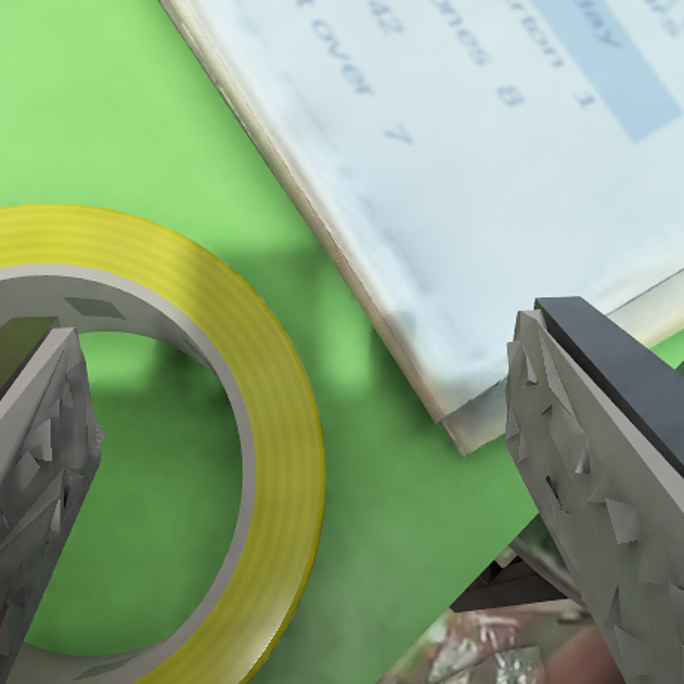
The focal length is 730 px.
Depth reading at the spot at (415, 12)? Estimated at 185 millimetres.
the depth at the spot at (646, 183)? Close to 177 millimetres.
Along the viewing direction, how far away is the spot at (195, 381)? Maybe 181 millimetres.
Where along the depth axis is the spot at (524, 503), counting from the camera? It's about 178 millimetres away.
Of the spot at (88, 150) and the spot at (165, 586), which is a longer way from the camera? The spot at (88, 150) is further.
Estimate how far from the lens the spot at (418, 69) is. Around 181 millimetres.
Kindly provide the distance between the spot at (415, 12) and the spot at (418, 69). About 15 millimetres apart.
